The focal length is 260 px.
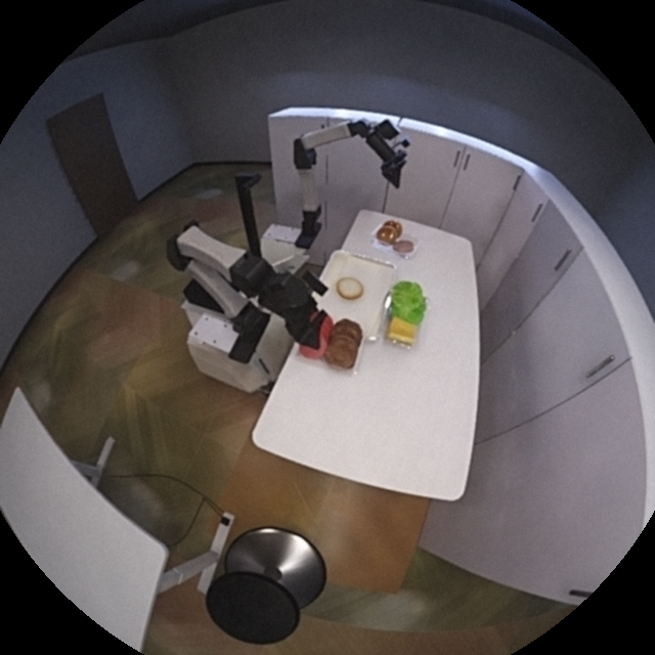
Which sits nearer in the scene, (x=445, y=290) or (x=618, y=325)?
(x=618, y=325)

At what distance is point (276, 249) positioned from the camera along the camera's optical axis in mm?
1163

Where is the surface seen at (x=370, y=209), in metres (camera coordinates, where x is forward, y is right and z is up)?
(1.601, 0.293, 0.796)

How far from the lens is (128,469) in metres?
1.162

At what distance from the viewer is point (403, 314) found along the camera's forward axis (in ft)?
2.686

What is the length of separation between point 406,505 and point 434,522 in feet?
0.688

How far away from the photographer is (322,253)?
2049 millimetres

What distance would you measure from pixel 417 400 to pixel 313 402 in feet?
0.969

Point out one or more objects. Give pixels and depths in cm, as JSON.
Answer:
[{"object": "white tray", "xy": [338, 264], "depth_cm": 99.6}, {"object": "clear box", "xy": [422, 331], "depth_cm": 78.9}, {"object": "green lettuce leaf", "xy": [403, 294], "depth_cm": 81.9}]

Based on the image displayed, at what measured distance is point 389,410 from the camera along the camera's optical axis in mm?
677

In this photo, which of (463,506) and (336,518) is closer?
(463,506)

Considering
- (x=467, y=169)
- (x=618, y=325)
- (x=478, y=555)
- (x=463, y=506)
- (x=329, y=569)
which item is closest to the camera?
(x=618, y=325)

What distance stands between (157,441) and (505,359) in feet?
6.613

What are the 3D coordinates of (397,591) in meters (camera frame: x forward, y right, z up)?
(0.854, 0.387, -1.453)

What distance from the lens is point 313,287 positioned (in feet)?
1.877

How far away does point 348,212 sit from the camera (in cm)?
167.1

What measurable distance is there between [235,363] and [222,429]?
18.40 inches

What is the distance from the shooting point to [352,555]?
1.004 meters
